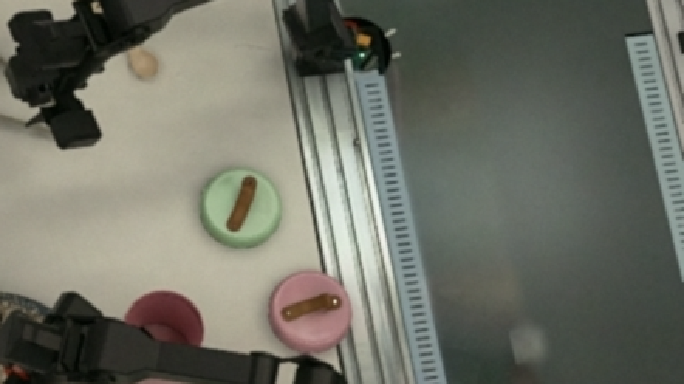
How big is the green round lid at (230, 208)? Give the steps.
Actual span ≈ 11.1 cm
Endpoints: (198, 208), (281, 208)
Apparent span = 281 - 198 = 83 px
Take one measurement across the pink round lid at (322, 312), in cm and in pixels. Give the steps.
Actual span ≈ 11.1 cm
Endpoints: (268, 312), (352, 312)
Apparent span = 352 - 268 = 84 px
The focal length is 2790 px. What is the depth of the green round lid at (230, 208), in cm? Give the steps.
Depth = focal length * actual span / apparent span = 2790 * 11.1 / 83 = 373.1 cm
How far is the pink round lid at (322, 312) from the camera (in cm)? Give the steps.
Depth = focal length * actual span / apparent span = 2790 * 11.1 / 84 = 368.7 cm
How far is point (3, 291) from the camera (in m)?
3.680
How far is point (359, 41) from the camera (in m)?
3.845
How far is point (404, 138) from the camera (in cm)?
379.1
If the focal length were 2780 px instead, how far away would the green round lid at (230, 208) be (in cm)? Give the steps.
Depth = focal length * actual span / apparent span = 2780 * 11.1 / 83 = 371.8 cm
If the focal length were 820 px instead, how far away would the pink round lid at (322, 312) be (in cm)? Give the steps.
Depth = focal length * actual span / apparent span = 820 * 11.1 / 84 = 108.4 cm
